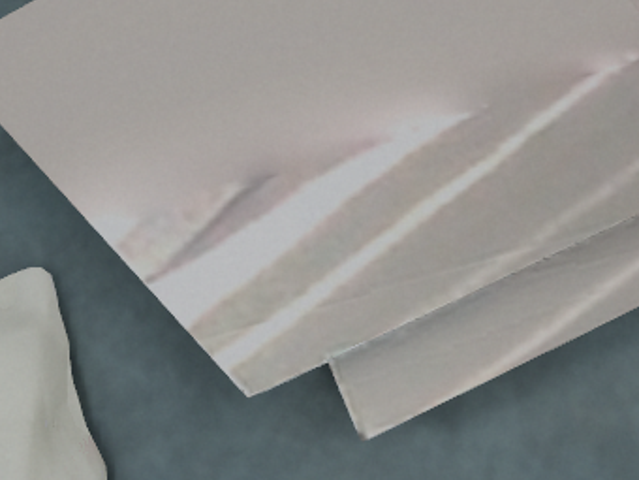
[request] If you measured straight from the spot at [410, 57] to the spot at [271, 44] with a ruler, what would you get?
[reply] 3.6cm
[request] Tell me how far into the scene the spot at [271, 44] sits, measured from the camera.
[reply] 21.7cm
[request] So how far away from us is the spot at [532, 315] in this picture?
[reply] 21.2cm
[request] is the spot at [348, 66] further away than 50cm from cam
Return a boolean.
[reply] False
